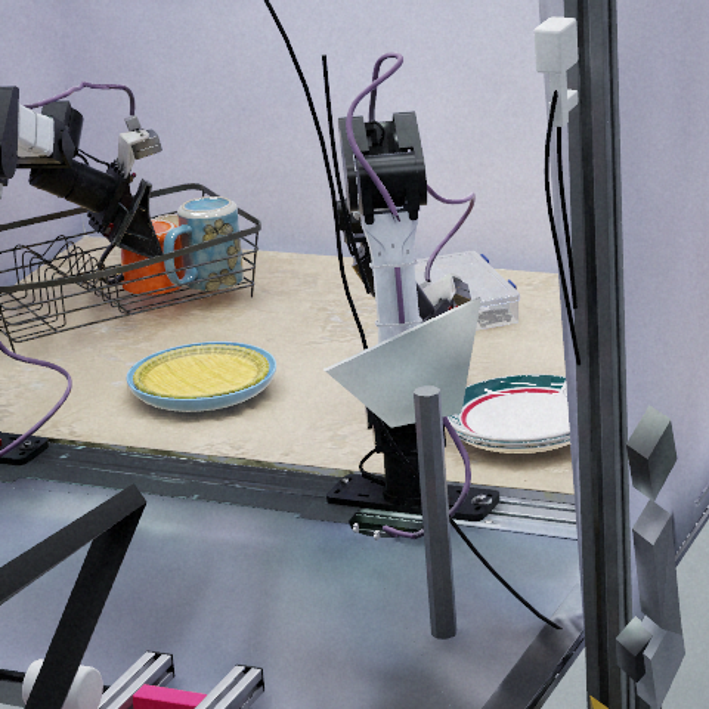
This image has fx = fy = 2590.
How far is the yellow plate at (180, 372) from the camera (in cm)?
335.9
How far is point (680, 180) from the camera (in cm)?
291.3
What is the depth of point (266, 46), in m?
3.814
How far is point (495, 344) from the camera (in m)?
3.500
